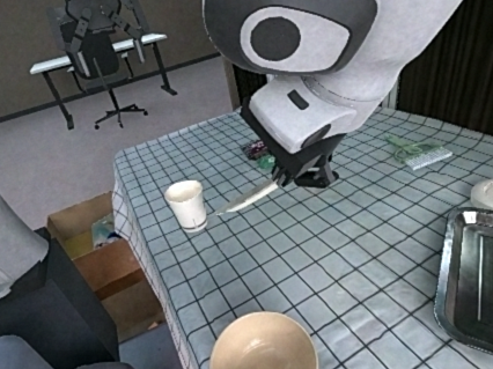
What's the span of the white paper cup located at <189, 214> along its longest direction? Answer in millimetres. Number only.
102
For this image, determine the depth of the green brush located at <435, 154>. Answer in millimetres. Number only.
666
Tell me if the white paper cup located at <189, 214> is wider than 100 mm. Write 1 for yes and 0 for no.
0
